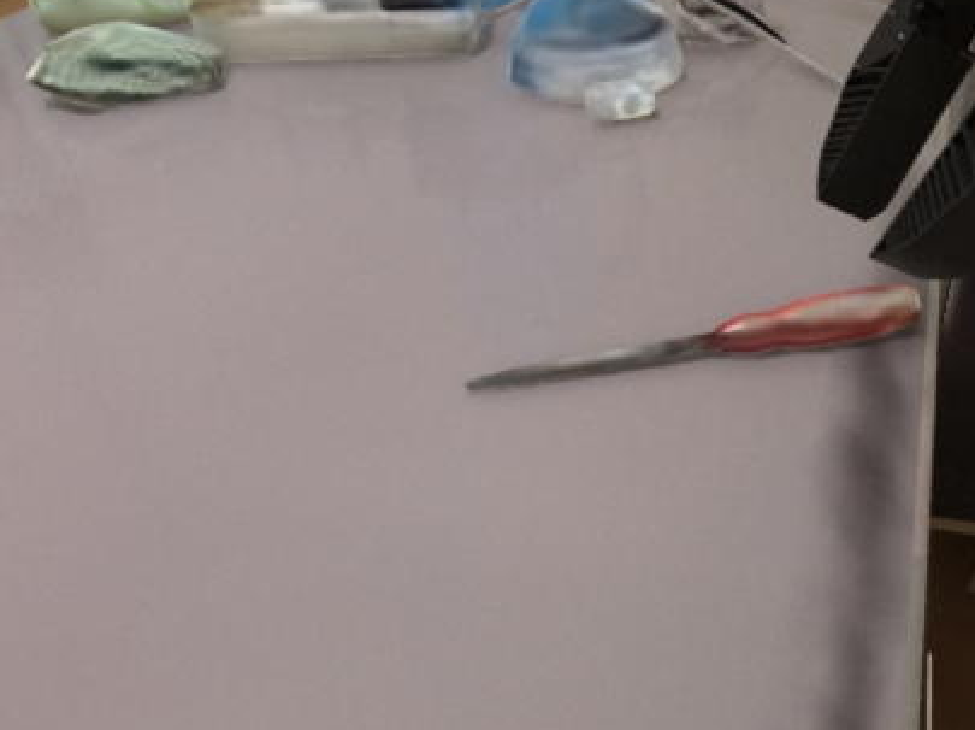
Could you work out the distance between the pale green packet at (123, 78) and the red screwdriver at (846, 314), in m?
0.478

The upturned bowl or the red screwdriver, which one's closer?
red screwdriver

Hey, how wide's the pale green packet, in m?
0.051

